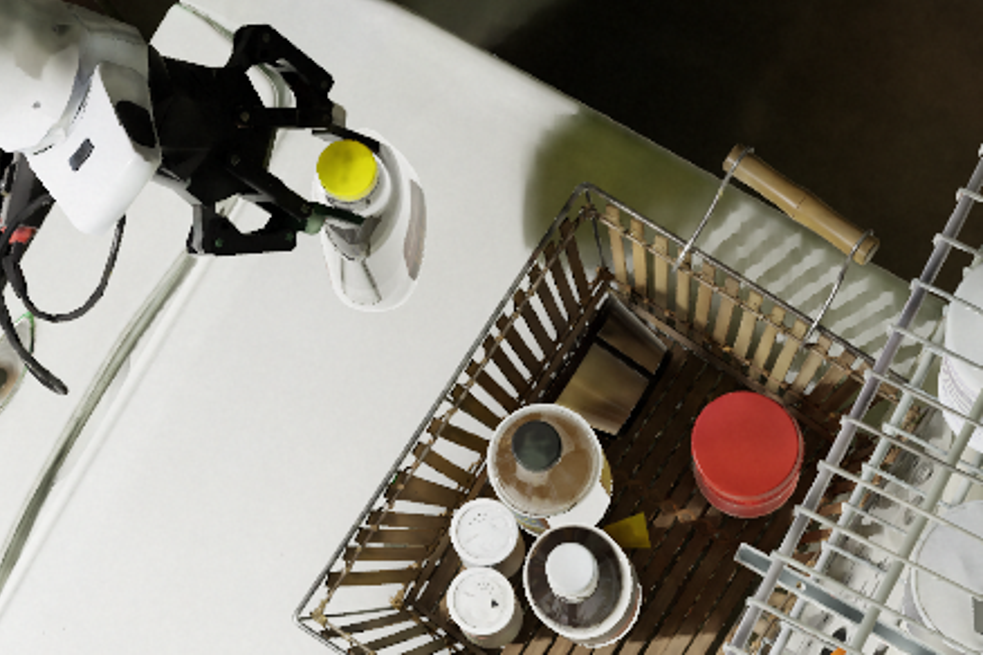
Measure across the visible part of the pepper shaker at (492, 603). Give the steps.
Actual size ≈ 3.9 cm
Opposite edges: (455, 622), (513, 594)
Size in the image = √((513 − 455)² + (622 − 594)²) = 64 px
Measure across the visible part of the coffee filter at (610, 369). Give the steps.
Actual size ≈ 5.7 cm
Opposite edges: (576, 347), (650, 396)
Size in the image = √((650 − 576)² + (396 − 347)²) = 89 px
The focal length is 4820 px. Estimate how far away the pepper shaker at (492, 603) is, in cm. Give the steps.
Distance = focal length × actual size / size in the image = 4820 × 3.9 / 64 = 293.7 cm
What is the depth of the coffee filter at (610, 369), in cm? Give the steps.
Distance = focal length × actual size / size in the image = 4820 × 5.7 / 89 = 308.7 cm
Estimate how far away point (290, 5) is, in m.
3.17
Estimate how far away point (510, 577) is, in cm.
302.9
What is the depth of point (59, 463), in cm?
313.3
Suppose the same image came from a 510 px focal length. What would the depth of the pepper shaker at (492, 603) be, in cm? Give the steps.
Distance = focal length × actual size / size in the image = 510 × 3.9 / 64 = 31.1 cm
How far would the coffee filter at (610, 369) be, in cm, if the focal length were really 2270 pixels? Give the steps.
Distance = focal length × actual size / size in the image = 2270 × 5.7 / 89 = 145.4 cm
